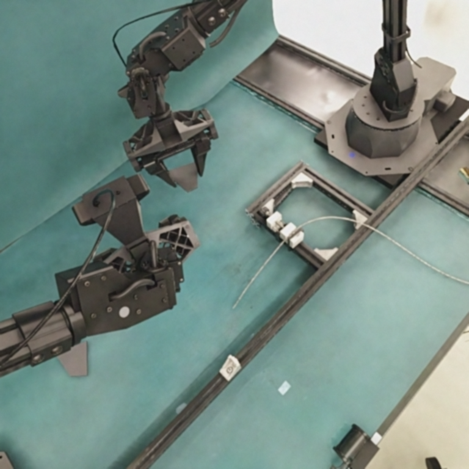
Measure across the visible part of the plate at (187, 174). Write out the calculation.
Actual span ~ 4.3 cm
Edges: (175, 182), (197, 175)
Span in pixels = sqrt((197 - 175)**2 + (182 - 175)**2) = 23 px
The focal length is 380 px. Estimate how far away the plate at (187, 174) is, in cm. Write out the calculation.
Depth = focal length * actual span / span in pixels = 380 * 4.3 / 23 = 71.0 cm
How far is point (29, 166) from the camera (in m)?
0.703
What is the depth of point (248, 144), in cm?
81.8
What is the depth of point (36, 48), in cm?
59.3
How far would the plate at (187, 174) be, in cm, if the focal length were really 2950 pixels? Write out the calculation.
Depth = focal length * actual span / span in pixels = 2950 * 4.3 / 23 = 551.5 cm
